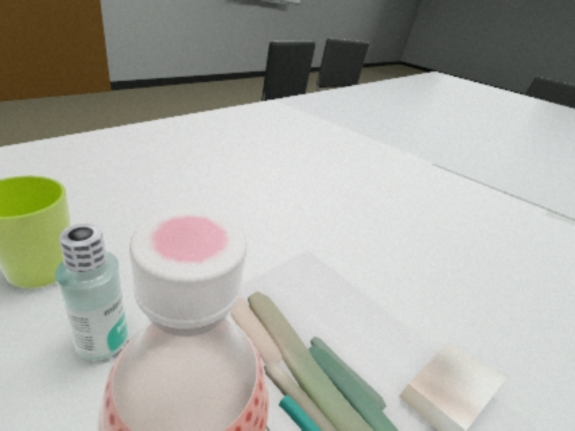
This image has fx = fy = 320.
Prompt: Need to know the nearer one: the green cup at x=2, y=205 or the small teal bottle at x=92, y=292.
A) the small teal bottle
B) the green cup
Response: A) the small teal bottle

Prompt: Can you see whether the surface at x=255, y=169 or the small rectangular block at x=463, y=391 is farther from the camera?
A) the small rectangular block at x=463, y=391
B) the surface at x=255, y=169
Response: B) the surface at x=255, y=169

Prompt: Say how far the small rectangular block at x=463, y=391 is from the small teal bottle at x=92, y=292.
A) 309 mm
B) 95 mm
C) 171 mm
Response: A) 309 mm

